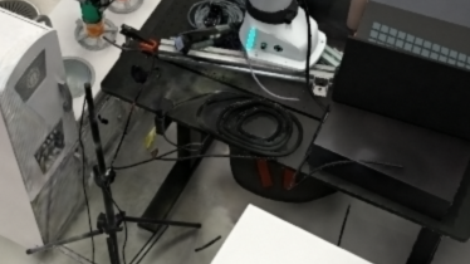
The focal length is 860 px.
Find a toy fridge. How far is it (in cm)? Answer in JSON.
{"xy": [43, 140], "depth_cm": 237.3}
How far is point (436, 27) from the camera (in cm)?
216.2
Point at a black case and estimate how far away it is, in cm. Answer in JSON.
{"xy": [424, 155], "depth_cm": 199.5}
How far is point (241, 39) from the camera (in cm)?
222.1
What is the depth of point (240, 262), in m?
1.87
